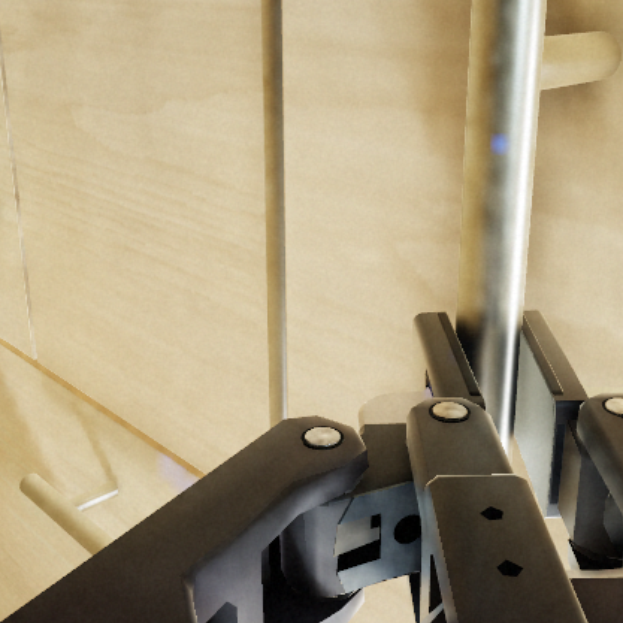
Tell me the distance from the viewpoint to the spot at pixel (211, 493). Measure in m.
about 0.107 metres

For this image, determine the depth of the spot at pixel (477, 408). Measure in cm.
about 12.6 centimetres

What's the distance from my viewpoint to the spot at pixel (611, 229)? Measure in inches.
about 6.6 inches

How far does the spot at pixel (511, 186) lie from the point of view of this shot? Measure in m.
about 0.143 metres

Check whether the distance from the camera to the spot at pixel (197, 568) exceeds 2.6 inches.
yes

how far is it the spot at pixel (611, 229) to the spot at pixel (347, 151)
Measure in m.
about 0.073 metres

